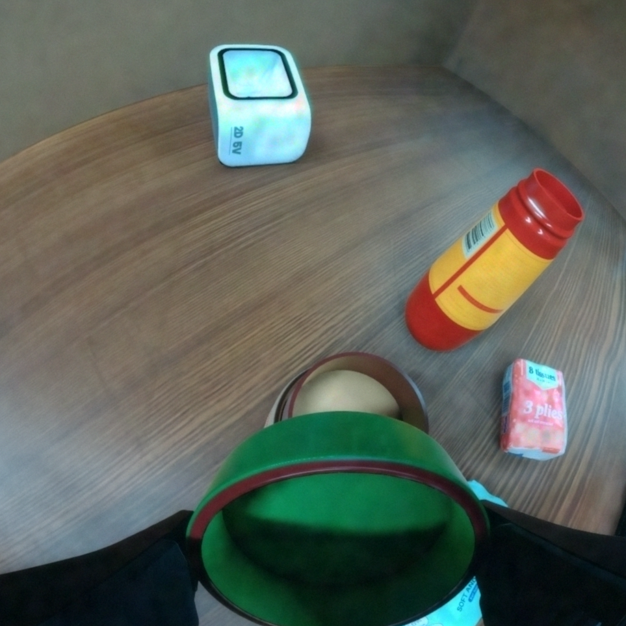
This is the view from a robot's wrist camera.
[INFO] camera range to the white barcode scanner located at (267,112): 10.4 inches.
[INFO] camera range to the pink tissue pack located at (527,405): 8.4 inches.
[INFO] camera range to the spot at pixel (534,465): 8.7 inches.
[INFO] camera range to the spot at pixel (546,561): 1.6 inches.
